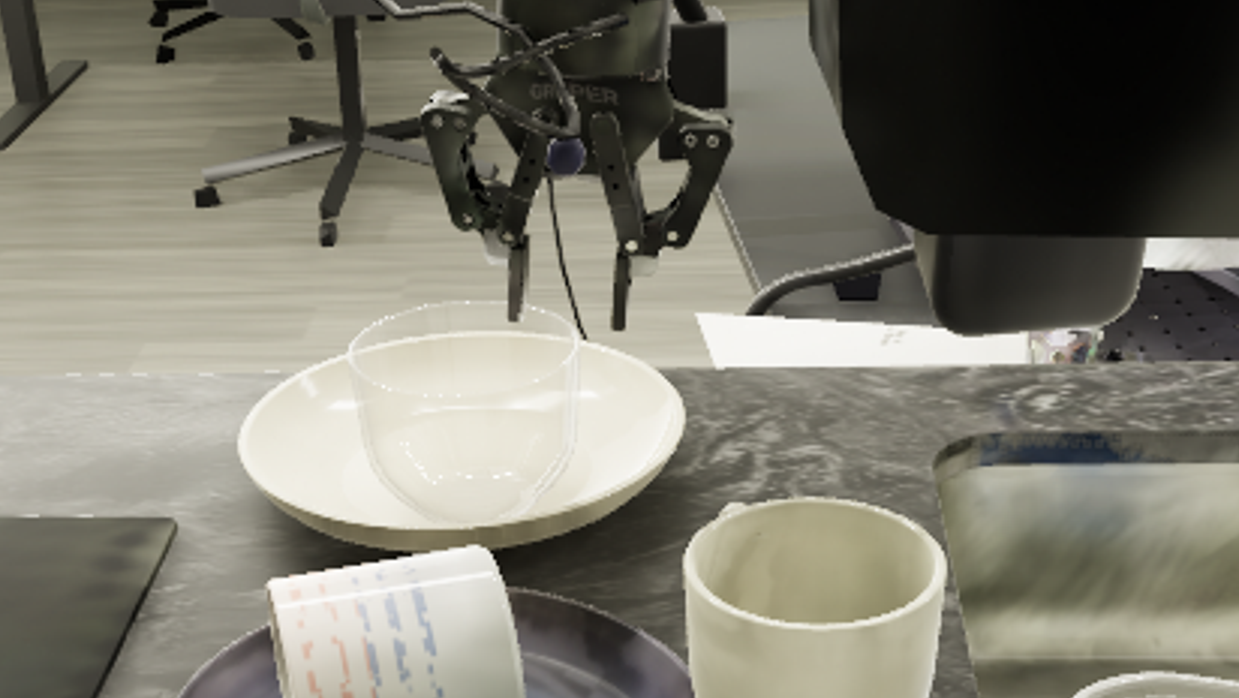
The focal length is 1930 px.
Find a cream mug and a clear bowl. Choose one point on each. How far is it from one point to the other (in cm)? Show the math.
Cream mug: at (825, 645), depth: about 65.7 cm
Clear bowl: at (476, 437), depth: about 88.9 cm
Offset in the image plane: about 14.5 cm
Depth offset = 88.9 - 65.7 = 23.2 cm
Total distance = sqrt(offset in the image plane^2 + depth offset^2) = sqrt(14.5^2 + 23.2^2) = 27.4 cm
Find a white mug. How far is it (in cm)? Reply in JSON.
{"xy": [434, 630], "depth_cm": 73.8}
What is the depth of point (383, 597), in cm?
74.4
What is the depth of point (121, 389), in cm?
113.2
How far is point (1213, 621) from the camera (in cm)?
105.9
